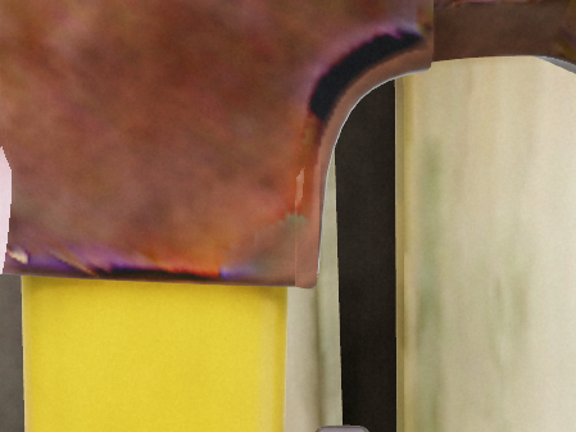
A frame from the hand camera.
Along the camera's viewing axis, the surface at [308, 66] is 8 cm out.
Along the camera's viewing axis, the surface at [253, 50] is 8 cm out.
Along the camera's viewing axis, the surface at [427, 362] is 17 cm out.
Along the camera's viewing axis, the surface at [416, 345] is 17 cm out.
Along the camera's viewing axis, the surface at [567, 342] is 17 cm out.
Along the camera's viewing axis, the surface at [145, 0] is 8 cm out.
